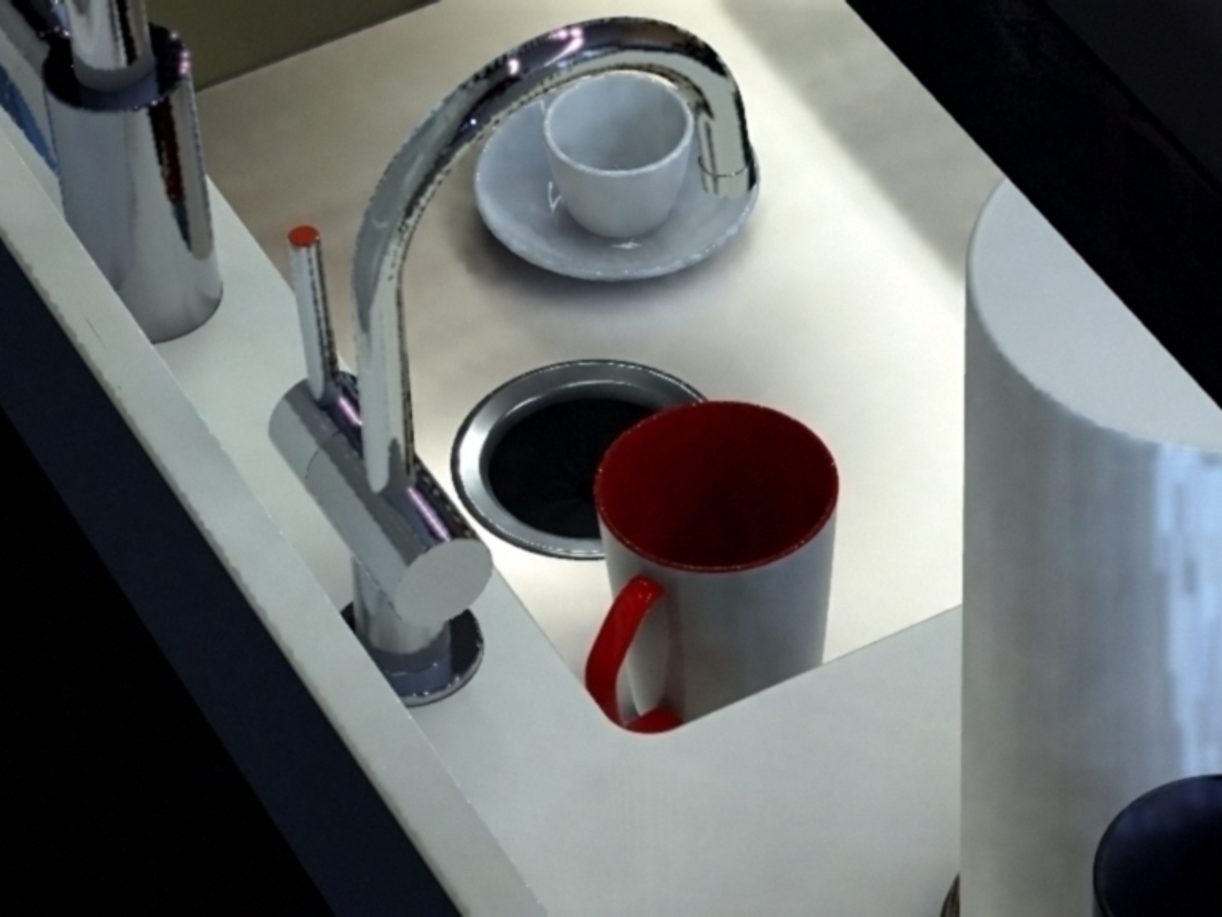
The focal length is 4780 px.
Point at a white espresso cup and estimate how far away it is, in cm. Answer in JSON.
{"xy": [635, 158], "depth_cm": 204.5}
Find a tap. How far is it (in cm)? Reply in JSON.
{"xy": [417, 540], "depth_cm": 155.8}
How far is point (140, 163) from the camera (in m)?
1.69
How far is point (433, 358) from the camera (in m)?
1.99
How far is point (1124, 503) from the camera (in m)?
1.26
